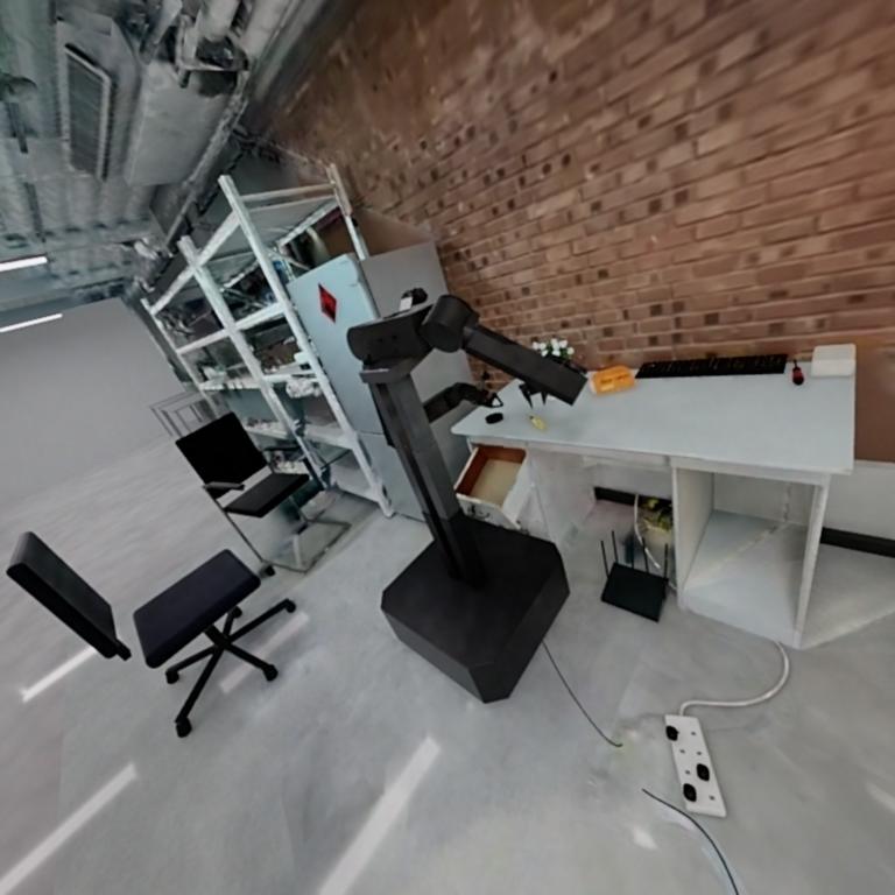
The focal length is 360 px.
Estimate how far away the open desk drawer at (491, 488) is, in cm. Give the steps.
True size ≈ 32.8 cm
Edges: (483, 519), (504, 446)
Apparent size = √((504 − 483)² + (519 − 446)²) = 76 px
Distance from the camera = focal length × true size / apparent size = 360 × 32.8 / 76 = 155.4 cm
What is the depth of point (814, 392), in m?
1.056
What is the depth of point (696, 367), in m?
1.376
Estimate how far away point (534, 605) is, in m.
1.312
